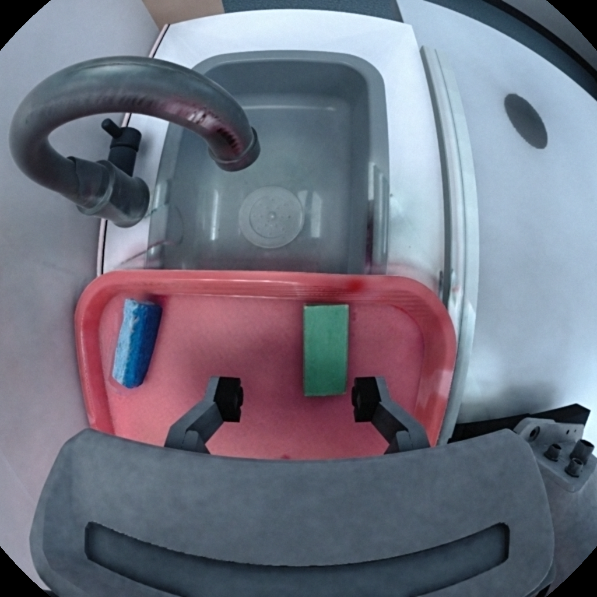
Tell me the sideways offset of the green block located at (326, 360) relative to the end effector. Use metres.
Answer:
Right: 0.019 metres.
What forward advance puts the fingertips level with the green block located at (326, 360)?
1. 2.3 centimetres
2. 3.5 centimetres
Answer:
2
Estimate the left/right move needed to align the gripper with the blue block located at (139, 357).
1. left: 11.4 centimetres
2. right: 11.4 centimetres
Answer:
1
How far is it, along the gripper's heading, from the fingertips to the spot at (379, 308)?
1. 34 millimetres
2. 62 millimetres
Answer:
2
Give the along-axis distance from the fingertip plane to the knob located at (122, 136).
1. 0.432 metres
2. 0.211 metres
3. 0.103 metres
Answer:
3
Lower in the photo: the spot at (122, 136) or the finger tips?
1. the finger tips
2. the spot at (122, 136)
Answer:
1
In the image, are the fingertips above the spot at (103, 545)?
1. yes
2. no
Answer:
1
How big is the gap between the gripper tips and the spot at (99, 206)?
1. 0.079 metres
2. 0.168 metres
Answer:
2
